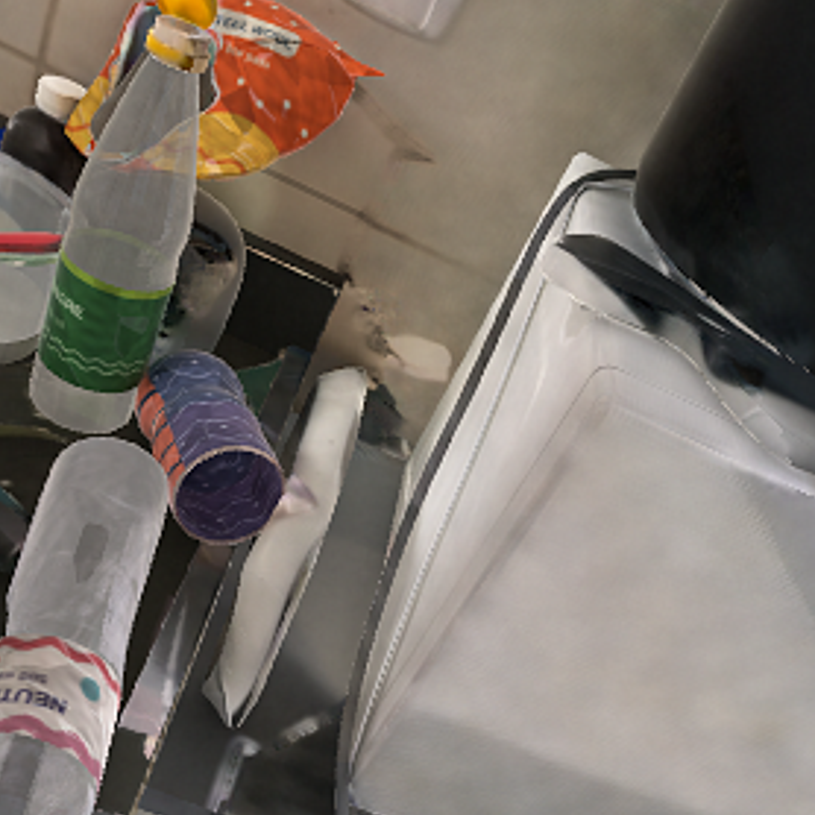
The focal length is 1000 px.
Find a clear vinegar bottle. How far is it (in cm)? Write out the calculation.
Position in the image: (98, 291)
Endpoints: (77, 430), (168, 67)
Size in pixels = √((168 − 77)² + (430 − 67)²) = 374 px
Real size ≈ 21.3 cm
Depth = focal length × real size / size in pixels = 1000 × 21.3 / 374 = 57.0 cm
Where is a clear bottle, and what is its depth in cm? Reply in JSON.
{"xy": [68, 690], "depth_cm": 39.3}
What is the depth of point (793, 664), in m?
0.438
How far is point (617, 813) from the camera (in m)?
0.512
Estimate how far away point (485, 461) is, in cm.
52.3
